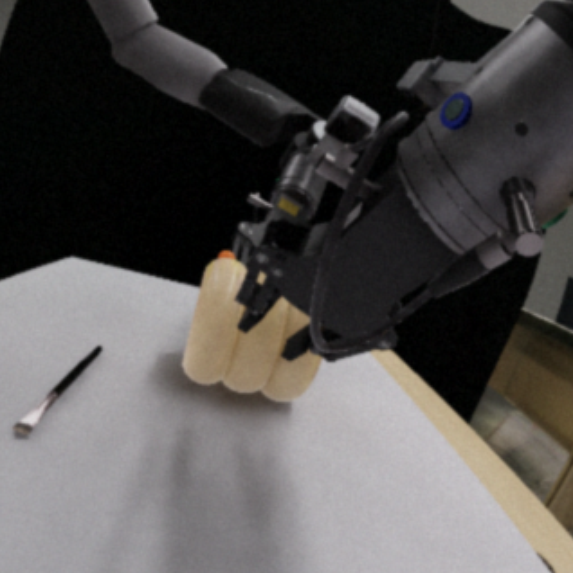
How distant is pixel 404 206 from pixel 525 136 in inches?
2.36

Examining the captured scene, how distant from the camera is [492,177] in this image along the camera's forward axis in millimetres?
119

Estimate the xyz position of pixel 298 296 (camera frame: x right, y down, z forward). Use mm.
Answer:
(6, 5, 216)

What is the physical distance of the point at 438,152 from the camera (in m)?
0.129

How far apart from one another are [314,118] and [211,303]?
0.396 m

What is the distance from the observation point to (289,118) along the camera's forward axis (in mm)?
569

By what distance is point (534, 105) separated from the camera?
10.2cm

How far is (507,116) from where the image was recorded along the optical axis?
0.109 m

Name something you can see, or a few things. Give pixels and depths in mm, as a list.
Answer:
- black makeup brush [58,391]: 234 mm

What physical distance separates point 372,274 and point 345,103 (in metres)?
0.262

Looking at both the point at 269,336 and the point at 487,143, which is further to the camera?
the point at 269,336

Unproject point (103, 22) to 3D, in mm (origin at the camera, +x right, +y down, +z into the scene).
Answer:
(-260, -411, 520)

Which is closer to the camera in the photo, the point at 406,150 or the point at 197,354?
the point at 406,150

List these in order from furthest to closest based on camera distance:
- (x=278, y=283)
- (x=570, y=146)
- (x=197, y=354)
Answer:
(x=197, y=354) > (x=278, y=283) > (x=570, y=146)

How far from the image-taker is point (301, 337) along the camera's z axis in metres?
0.258

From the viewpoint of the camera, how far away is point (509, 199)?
0.115 meters

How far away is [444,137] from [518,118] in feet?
0.089

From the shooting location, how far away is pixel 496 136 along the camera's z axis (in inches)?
4.46
